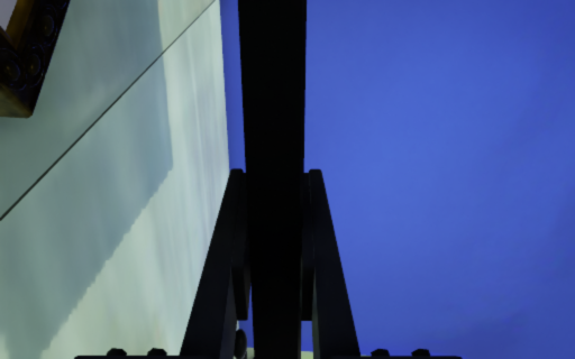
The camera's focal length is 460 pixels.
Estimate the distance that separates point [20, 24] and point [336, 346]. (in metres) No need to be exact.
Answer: ~0.17 m
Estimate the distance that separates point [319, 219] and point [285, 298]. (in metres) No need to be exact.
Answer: ~0.03 m
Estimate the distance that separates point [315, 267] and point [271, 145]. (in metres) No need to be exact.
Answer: ~0.03 m
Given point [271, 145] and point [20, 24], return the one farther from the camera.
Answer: point [20, 24]
